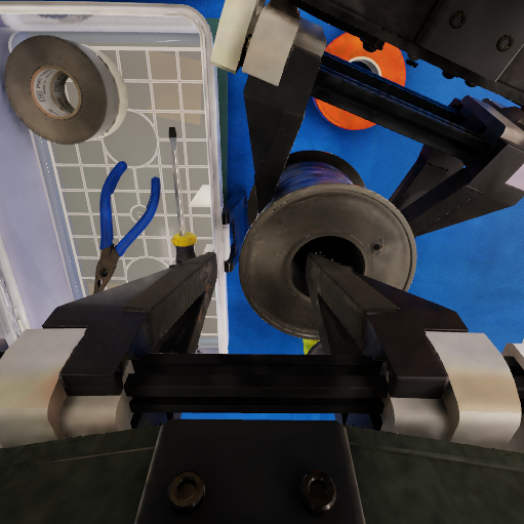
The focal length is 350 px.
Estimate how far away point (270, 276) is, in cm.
16.0
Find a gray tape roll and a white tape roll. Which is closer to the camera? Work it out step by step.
Gray tape roll: pixel (34, 103), depth: about 26.0 cm
White tape roll: pixel (118, 122), depth: about 29.1 cm
Depths: 26.0 < 29.1
Answer: gray tape roll
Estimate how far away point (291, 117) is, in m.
0.133
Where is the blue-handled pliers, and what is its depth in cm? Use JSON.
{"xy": [106, 240], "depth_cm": 33.4}
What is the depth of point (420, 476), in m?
0.053
